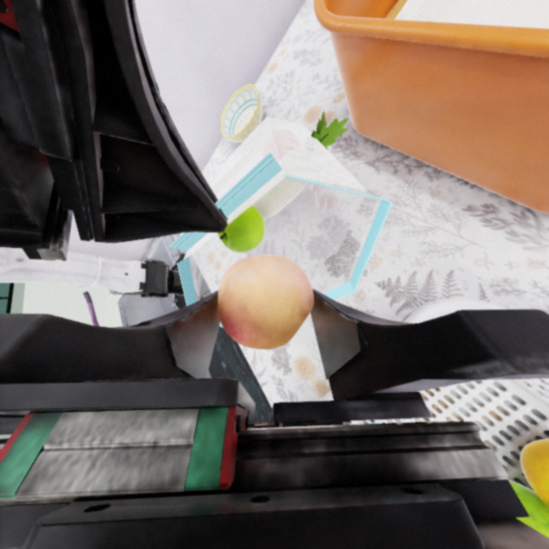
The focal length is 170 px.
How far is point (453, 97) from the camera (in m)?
0.151
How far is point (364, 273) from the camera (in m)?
0.277
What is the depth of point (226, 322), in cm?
11.5
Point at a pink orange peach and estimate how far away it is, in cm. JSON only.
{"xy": [282, 298], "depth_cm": 10.6}
